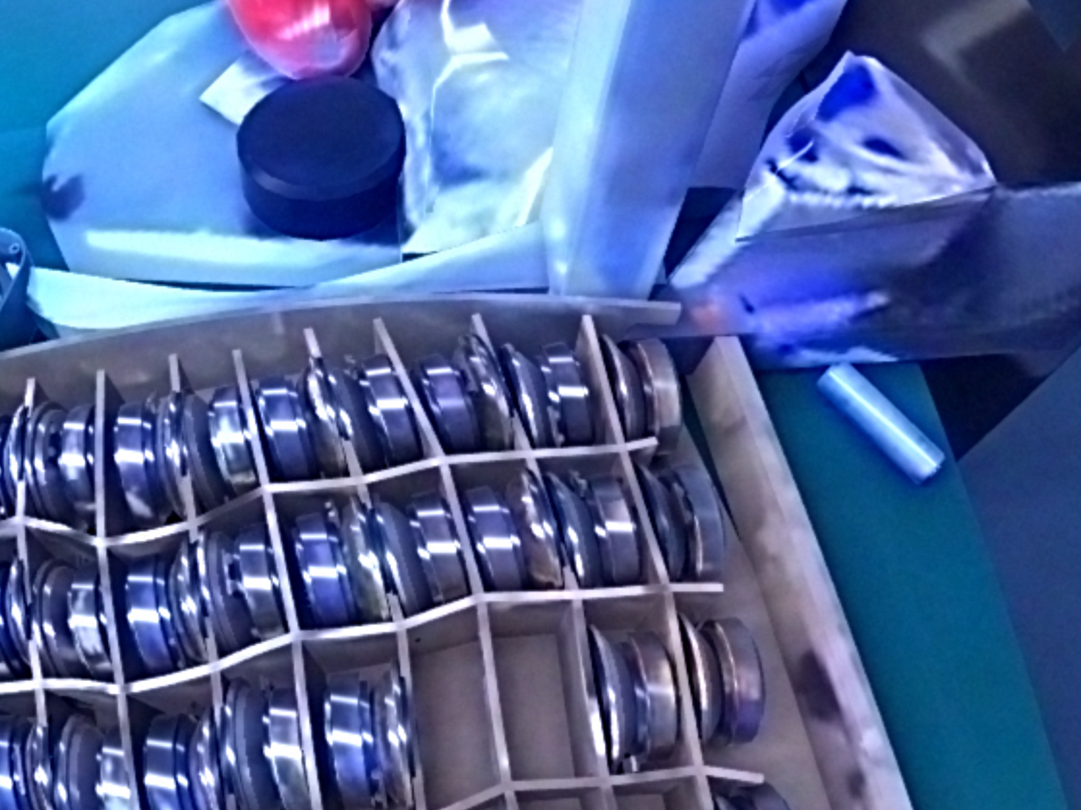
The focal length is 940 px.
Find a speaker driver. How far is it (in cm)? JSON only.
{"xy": [720, 700], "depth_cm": 29.1}
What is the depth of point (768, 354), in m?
0.40
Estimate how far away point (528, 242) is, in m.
0.36
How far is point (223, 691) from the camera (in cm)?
25.3
